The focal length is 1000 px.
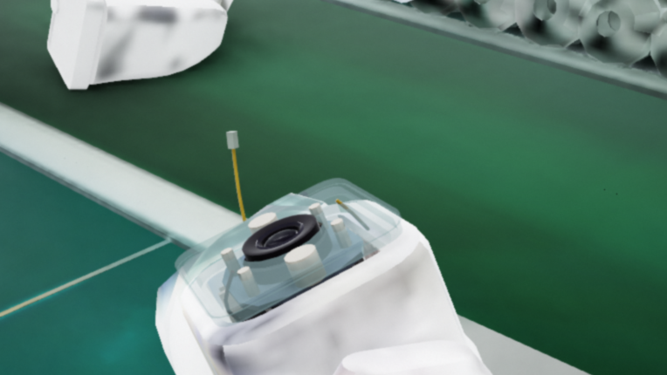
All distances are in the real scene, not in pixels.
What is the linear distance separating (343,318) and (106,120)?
0.49 m

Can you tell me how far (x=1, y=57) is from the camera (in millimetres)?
797

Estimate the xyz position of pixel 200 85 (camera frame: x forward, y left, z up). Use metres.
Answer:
(0.766, 0.102, 0.078)

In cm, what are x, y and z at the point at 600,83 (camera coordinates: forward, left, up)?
(83.0, -22.1, 8.6)

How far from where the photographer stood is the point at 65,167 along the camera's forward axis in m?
0.61

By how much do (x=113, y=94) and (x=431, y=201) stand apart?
0.27 m

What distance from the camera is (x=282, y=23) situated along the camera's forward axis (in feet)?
3.05

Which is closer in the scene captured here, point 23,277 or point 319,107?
point 23,277

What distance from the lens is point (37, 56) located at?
31.67 inches

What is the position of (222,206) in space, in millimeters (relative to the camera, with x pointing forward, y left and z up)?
(588, 65, -11)

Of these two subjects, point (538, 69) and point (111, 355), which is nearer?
point (111, 355)

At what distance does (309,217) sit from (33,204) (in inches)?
13.76

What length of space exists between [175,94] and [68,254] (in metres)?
0.24

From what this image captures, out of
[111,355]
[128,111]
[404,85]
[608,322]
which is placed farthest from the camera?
[404,85]

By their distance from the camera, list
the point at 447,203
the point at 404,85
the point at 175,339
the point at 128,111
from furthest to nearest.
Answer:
the point at 404,85, the point at 128,111, the point at 447,203, the point at 175,339

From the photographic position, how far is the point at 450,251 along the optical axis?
1.824 feet

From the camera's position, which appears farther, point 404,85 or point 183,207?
point 404,85

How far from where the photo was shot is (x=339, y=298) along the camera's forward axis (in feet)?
0.78

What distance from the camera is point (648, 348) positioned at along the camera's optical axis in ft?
1.58

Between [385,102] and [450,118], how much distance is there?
53 millimetres

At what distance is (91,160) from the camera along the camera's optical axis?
62.2 centimetres

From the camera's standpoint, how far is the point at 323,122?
28.15 inches

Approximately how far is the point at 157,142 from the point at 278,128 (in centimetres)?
8.7
